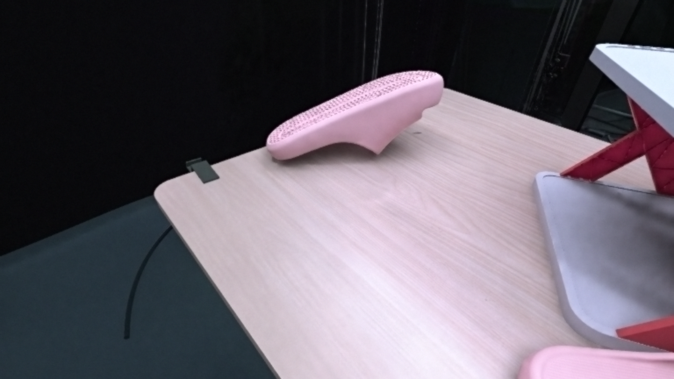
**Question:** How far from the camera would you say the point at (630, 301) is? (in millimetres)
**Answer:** The distance from the camera to the point at (630, 301) comes out to 290 mm.

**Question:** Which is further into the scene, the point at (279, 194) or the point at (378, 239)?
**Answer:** Of the point at (279, 194) and the point at (378, 239), the one with the larger depth is the point at (279, 194).

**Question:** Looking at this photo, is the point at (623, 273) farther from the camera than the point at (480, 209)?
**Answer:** No.

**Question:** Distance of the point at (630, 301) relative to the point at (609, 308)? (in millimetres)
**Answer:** Between the point at (609, 308) and the point at (630, 301), the distance is 24 mm.

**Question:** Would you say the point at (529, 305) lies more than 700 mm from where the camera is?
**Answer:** No.

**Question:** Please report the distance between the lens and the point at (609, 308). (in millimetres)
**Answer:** The photo places the point at (609, 308) at a depth of 283 mm.

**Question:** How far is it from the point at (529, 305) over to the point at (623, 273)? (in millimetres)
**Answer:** The 3D distance between the point at (529, 305) and the point at (623, 273) comes to 100 mm.

